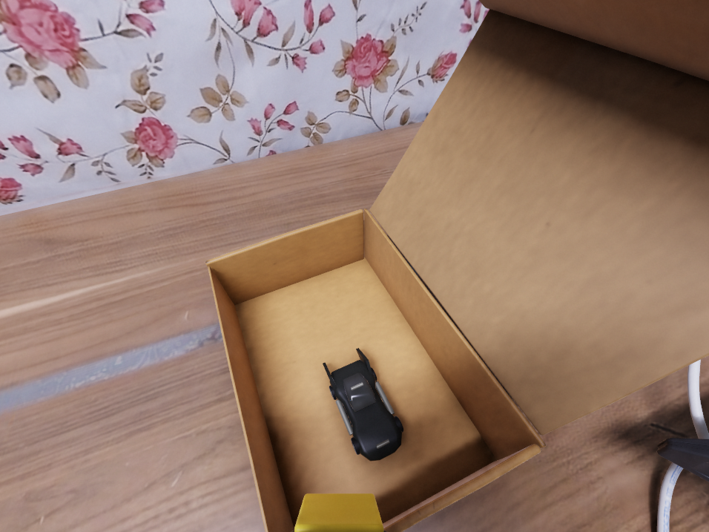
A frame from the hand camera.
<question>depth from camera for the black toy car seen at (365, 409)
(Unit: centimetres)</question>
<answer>20.1 centimeters</answer>
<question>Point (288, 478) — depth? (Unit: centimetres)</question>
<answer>18.4 centimeters</answer>
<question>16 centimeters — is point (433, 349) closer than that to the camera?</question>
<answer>no</answer>
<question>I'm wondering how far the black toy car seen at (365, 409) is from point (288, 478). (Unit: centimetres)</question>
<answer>6.7 centimeters</answer>
